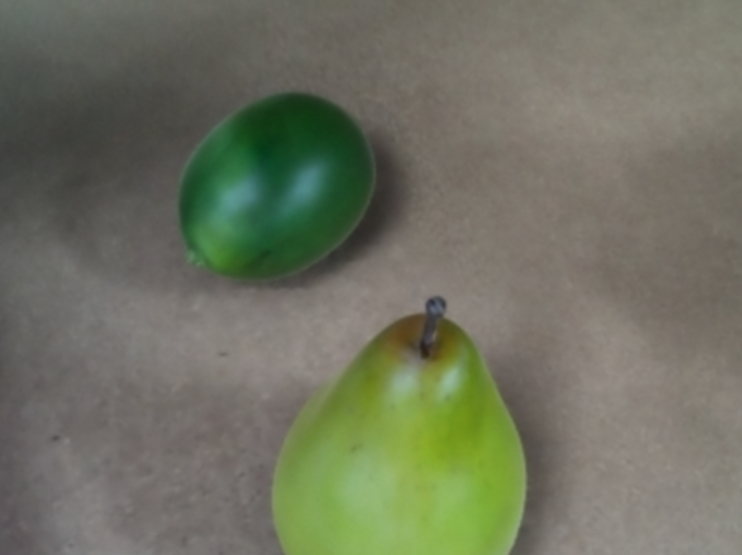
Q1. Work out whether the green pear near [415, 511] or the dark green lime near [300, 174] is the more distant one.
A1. the dark green lime

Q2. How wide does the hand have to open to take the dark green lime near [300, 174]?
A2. approximately 0.067 m

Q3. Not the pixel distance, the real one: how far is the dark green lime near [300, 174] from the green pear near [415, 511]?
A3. approximately 0.129 m

